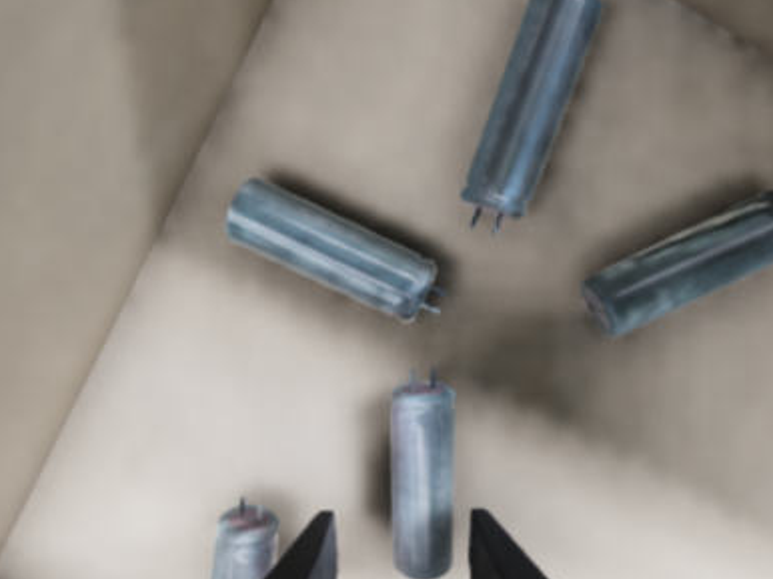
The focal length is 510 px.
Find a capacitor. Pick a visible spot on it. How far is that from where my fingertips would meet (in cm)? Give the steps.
Where the fingertips would meet: pixel (403, 536), depth ~ 10.4 cm
Capacitor: pixel (431, 493), depth ~ 10.4 cm
Ahead = object depth - fingertip depth = 10.4 - 10.4 = 0.0 cm
Right of the fingertips ~ 0.6 cm
Down from the fingertips ~ -0.8 cm
Distance = sqrt(ahead**2 + right**2 + down**2) = sqrt(0.0**2 + 0.6**2 + (-0.8)**2) = 1.0 cm
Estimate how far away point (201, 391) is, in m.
0.12
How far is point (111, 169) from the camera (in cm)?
8.2
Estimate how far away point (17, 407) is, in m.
0.09
